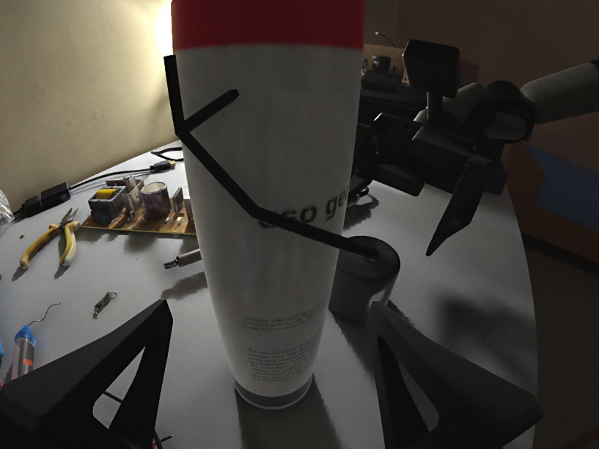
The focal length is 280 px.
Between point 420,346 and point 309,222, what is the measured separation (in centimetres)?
5.0

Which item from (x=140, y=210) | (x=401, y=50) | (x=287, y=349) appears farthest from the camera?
(x=401, y=50)

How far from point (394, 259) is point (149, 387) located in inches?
6.93

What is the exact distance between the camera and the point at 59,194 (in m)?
0.325

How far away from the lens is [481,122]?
0.816ft

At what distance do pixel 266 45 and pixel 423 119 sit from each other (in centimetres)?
24.2

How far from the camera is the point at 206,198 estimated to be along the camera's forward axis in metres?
0.071

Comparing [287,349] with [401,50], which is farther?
[401,50]

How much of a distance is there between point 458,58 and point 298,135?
0.182 metres

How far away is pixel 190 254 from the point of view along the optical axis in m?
0.243

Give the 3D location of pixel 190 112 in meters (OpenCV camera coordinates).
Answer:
(-0.025, -0.026, 0.059)

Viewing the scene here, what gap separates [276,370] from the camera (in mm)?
118

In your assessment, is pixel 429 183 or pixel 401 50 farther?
pixel 401 50

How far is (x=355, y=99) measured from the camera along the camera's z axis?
65 mm

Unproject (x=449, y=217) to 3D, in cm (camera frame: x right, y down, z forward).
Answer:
(10.7, -0.3, 18.4)

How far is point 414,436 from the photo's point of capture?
0.257 feet

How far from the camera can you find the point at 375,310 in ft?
0.350
